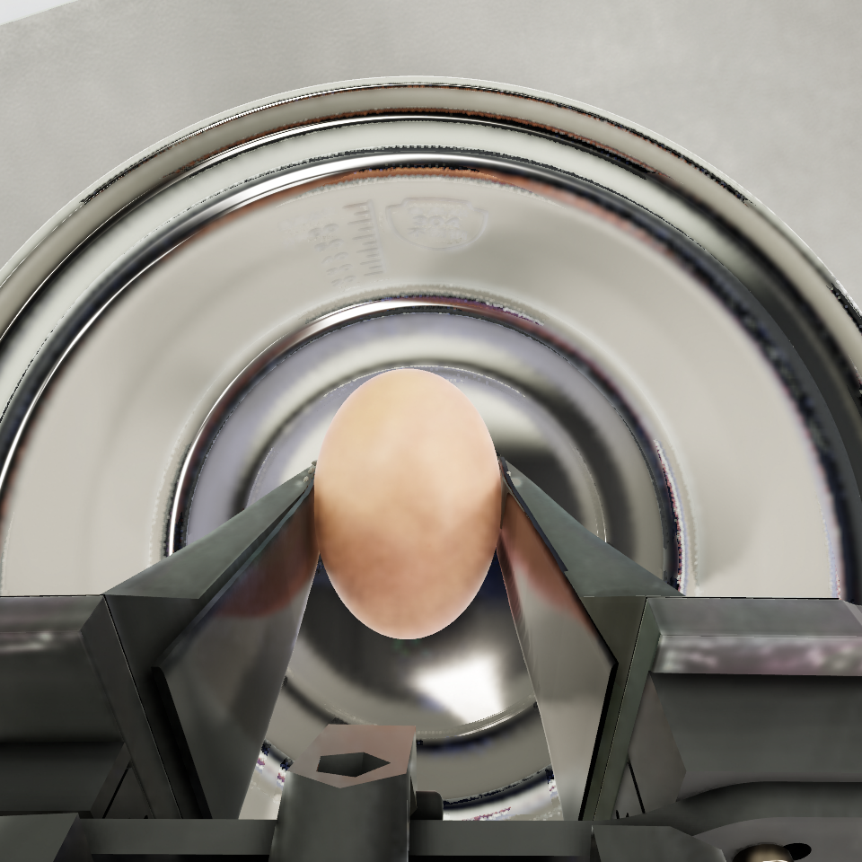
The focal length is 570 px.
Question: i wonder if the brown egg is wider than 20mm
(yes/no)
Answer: Yes.

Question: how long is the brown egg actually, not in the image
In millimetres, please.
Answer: About 56mm.

